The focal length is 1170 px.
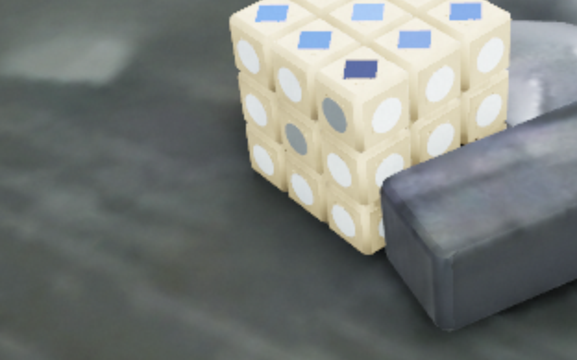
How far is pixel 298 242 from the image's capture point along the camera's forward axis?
34.6cm

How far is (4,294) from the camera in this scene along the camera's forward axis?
0.341 meters

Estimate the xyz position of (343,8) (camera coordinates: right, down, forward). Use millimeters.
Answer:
(15, -48, 332)

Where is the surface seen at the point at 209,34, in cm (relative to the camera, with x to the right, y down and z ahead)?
(-2.9, -5.3, 43.4)

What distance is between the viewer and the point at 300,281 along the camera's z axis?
13.13 inches

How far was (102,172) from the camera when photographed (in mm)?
379

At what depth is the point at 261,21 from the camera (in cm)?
33.1

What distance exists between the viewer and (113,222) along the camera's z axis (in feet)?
1.183

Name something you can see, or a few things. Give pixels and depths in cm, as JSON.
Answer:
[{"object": "cream puzzle cube", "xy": [346, 76], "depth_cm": 30.7}]

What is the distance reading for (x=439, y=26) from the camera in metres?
0.323

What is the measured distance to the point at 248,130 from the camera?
359 mm
